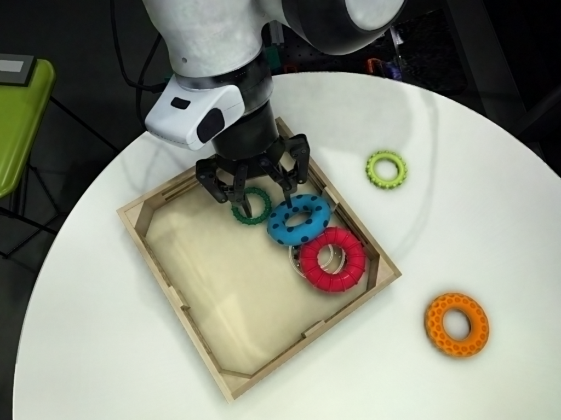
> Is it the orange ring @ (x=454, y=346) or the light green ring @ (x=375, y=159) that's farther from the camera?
light green ring
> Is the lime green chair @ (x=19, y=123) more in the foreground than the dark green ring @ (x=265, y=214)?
No.
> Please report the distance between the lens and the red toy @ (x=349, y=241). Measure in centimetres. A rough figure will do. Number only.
52
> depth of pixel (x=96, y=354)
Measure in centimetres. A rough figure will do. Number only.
51
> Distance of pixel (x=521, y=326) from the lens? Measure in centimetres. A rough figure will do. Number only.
54
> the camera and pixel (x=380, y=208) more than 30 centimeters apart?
Yes.
